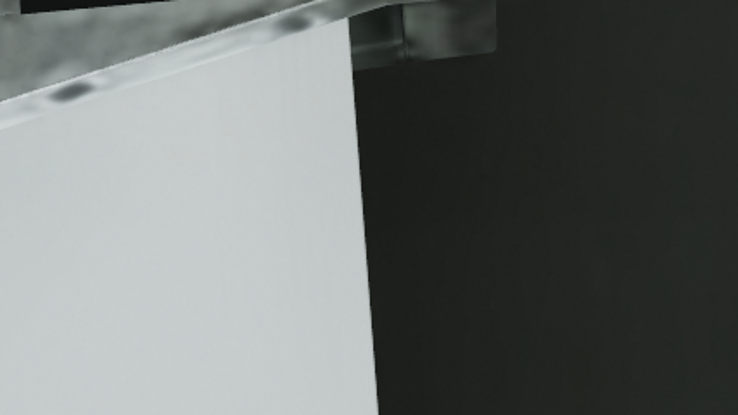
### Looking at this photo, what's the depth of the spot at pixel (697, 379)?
~2.03 m

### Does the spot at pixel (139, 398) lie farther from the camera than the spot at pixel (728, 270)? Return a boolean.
False

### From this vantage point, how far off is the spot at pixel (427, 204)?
~2.06 m

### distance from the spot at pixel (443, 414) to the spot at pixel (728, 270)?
~0.14 m

